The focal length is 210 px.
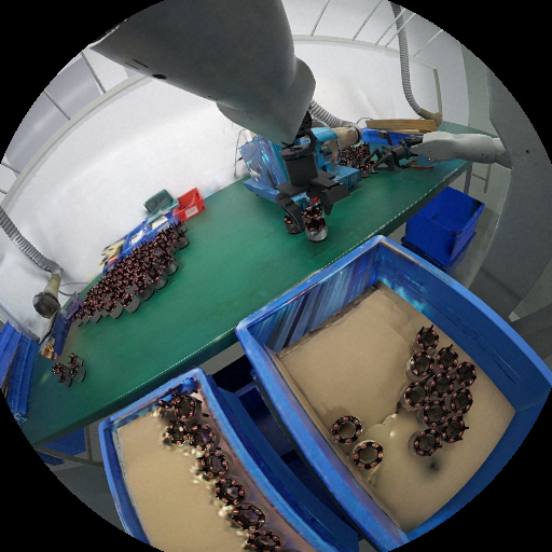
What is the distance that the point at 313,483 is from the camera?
35.1 centimetres

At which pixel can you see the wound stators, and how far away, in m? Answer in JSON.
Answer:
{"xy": [192, 435], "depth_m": 0.241}

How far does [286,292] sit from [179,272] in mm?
341

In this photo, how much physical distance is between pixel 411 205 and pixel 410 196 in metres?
0.052

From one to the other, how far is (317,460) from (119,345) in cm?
52.9

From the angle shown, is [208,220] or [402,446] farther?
[208,220]

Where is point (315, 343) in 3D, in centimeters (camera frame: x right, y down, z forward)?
(8.1, 13.9, 40.3)

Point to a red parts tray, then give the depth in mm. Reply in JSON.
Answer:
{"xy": [184, 211], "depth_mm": 786}

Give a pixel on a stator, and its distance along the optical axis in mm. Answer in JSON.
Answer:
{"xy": [318, 232], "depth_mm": 426}

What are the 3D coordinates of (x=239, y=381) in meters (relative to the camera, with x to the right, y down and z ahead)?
(-0.107, 0.312, 0.548)

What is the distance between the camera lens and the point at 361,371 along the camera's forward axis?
331 mm

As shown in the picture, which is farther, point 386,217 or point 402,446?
point 386,217

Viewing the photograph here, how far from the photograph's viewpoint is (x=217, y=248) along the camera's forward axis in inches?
22.11

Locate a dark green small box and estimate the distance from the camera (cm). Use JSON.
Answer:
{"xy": [151, 203], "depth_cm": 76.2}

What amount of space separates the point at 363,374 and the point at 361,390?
32 millimetres

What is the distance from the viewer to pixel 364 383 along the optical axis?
12.35 inches

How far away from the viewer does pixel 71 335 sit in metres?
0.539

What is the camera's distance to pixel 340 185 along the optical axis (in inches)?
11.39

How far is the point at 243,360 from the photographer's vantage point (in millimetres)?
513

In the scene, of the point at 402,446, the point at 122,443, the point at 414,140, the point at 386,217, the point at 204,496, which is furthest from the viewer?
the point at 414,140

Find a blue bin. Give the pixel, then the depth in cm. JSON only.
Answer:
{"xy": [244, 445], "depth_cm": 21.2}

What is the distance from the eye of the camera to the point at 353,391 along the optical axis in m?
0.310
